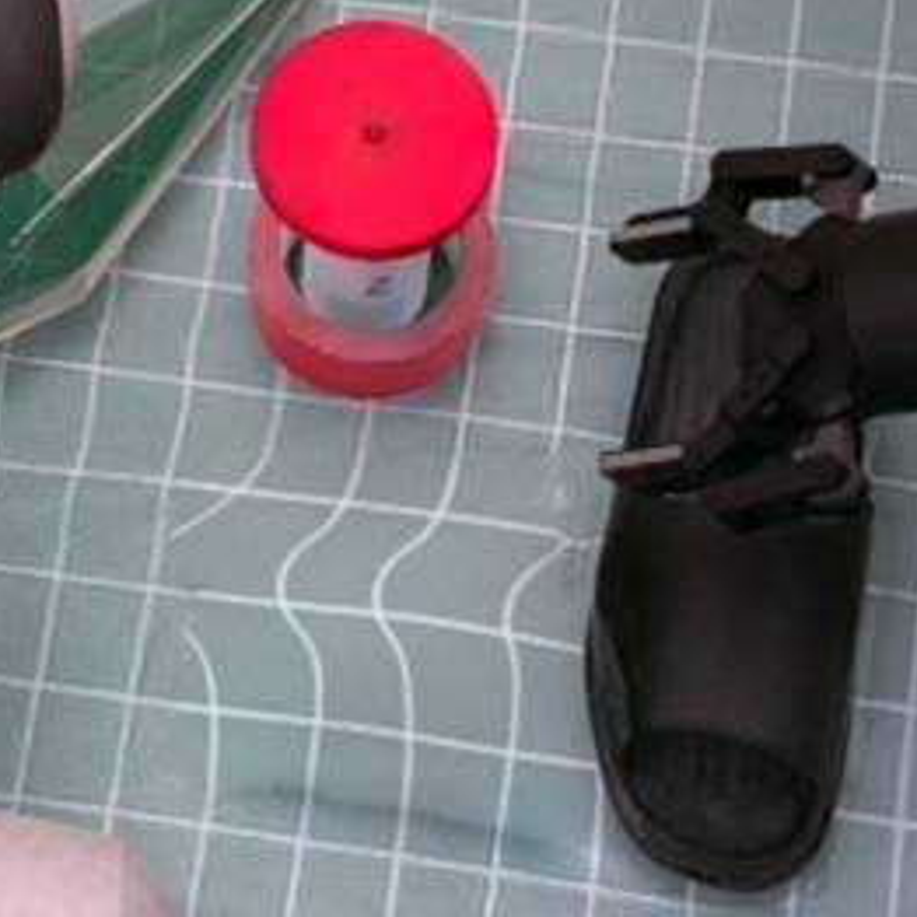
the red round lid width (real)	0.10 m.
